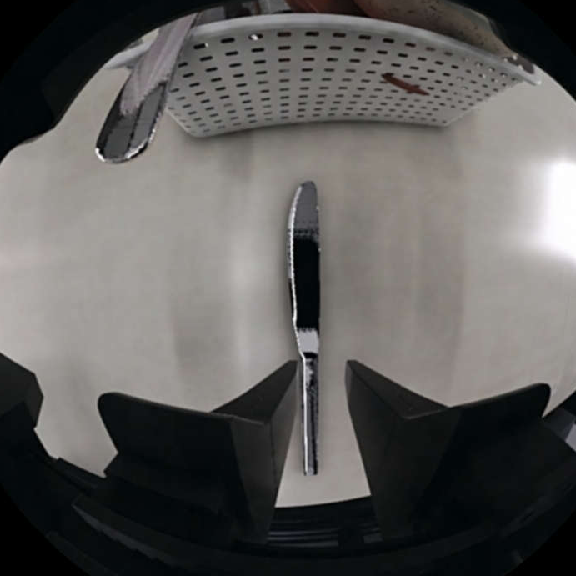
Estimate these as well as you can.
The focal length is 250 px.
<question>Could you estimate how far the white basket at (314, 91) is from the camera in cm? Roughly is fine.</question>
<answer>9 cm</answer>
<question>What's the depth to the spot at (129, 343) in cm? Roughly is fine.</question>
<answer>15 cm</answer>
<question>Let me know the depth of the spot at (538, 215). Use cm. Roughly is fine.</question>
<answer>14 cm</answer>
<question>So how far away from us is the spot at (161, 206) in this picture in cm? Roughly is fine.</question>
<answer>14 cm</answer>
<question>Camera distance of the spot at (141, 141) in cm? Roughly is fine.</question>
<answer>5 cm</answer>
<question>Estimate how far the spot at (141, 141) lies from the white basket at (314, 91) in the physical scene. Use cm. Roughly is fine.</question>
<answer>9 cm</answer>
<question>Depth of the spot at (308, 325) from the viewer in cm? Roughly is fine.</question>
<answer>14 cm</answer>
